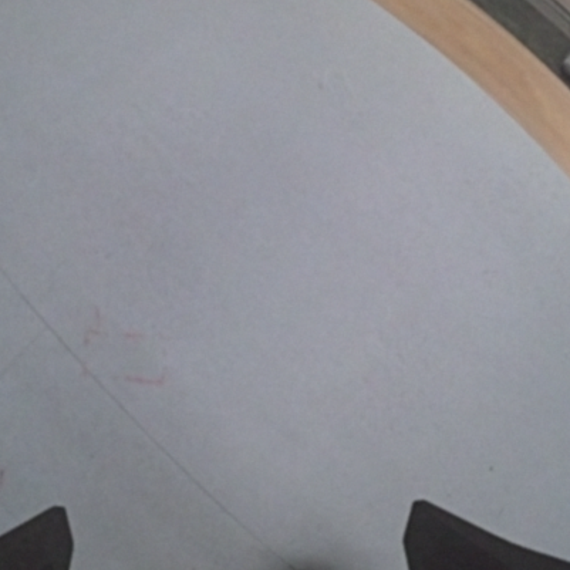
Q: Estimate how far from the lens point (x=410, y=526) is.
A) 0.063 meters B) 0.163 meters C) 0.263 meters D) 0.101 meters
A: D
Q: Could you work out the distance between point (x=424, y=532) and point (x=472, y=542)?
A) 0.010 meters B) 0.098 meters C) 0.021 meters D) 0.046 meters
A: C
Q: What distance is point (x=506, y=549) from the camera at?
A) 0.019 meters B) 0.036 meters C) 0.068 meters
A: C
Q: Tell me the distance from the viewpoint to point (x=60, y=512).
A) 0.162 meters B) 0.091 meters C) 0.051 meters D) 0.290 meters
A: B
Q: Could you estimate how far point (x=54, y=549) is from the camera?
A) 0.042 meters B) 0.021 meters C) 0.084 meters
A: C
Q: What's the depth to point (x=472, y=542)?
A) 0.074 meters B) 0.024 meters C) 0.042 meters
A: A
Q: Would you say point (x=424, y=532) lies more than 0.2 meters from where the camera is?
A) Yes B) No
A: B
Q: What's the depth to point (x=452, y=542)?
A) 0.080 meters B) 0.052 meters C) 0.122 meters
A: A
